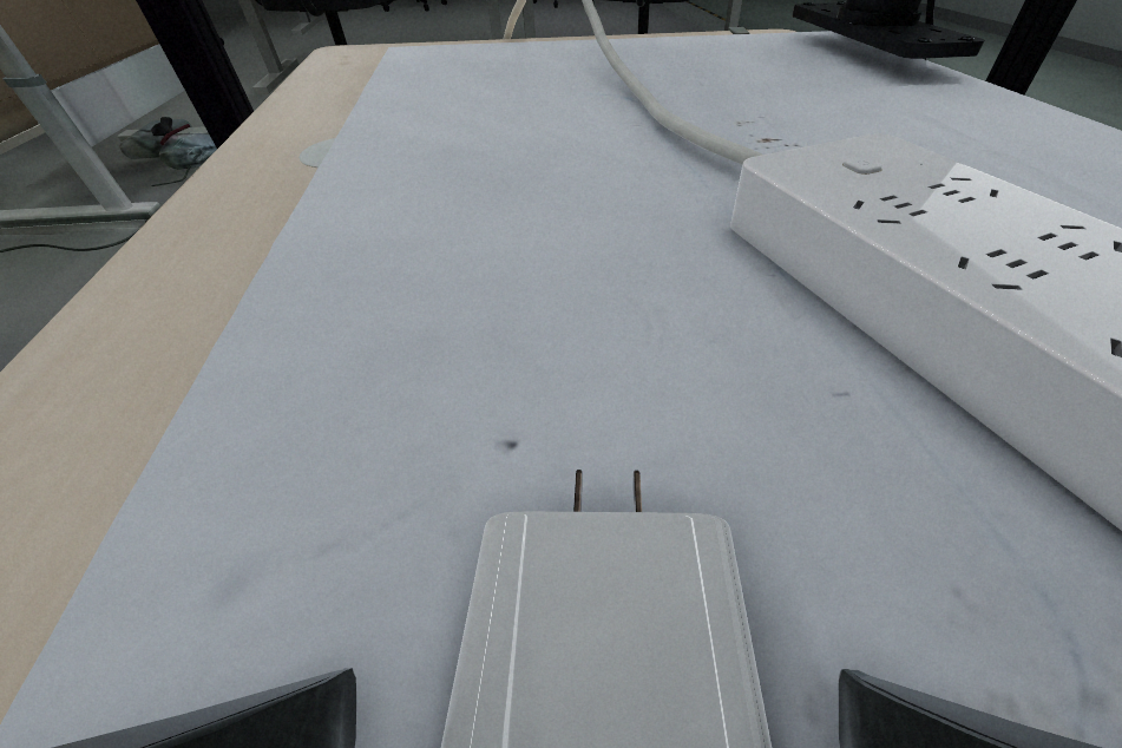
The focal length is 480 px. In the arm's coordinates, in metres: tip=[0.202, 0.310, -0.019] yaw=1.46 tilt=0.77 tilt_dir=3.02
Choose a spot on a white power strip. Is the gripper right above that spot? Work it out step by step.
White power strip: pixel (905, 231)
Spot straight below the gripper: (593, 742)
Error right in the picture ≈ 0.101 m
Error up in the picture ≈ 0.130 m
Picture right, in the arm's axes = (cos(yaw), sin(yaw)) = (cos(1.46), sin(1.46)) = (0.111, 0.994)
Picture up, in the arm's axes = (-sin(yaw), cos(yaw)) = (-0.994, 0.111)
Move = error right × picture right + error up × picture up = 0.101 × (0.111, 0.994) + 0.130 × (-0.994, 0.111) = (-0.118, 0.115) m
Target = tip + move = (0.202, 0.310) + (-0.118, 0.115) = (0.084, 0.425) m
Distance to move = √((-0.118)² + 0.115²) = 0.165 m
Lined up (within 0.02 m)? 0.165 ≥ 0.02, so no
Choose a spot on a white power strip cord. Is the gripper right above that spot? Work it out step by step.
White power strip cord: pixel (634, 85)
Spot straight below the gripper: (593, 742)
Error right in the picture ≈ 0.025 m
Error up in the picture ≈ 0.379 m
Picture right, in the arm's axes = (cos(yaw), sin(yaw)) = (cos(1.46), sin(1.46)) = (0.111, 0.994)
Picture up, in the arm's axes = (-sin(yaw), cos(yaw)) = (-0.994, 0.111)
Move = error right × picture right + error up × picture up = 0.025 × (0.111, 0.994) + 0.379 × (-0.994, 0.111) = (-0.374, 0.067) m
Target = tip + move = (0.202, 0.310) + (-0.374, 0.067) = (-0.172, 0.377) m
Distance to move = √((-0.374)² + 0.067²) = 0.380 m
Lined up (within 0.02 m)? 0.380 ≥ 0.02, so no
